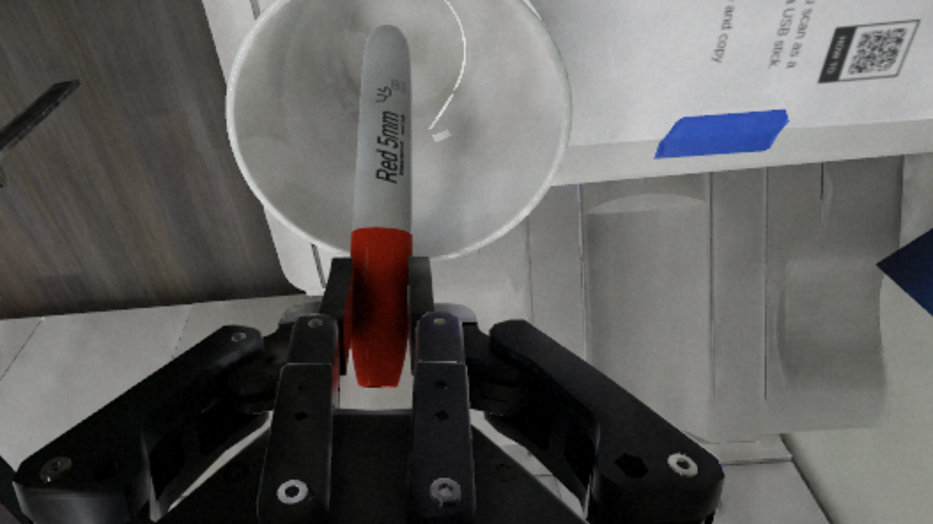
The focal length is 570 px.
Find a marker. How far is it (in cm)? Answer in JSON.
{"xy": [385, 183], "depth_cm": 20.2}
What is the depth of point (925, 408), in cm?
79.2
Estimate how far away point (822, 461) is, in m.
1.02
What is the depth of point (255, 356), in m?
0.14
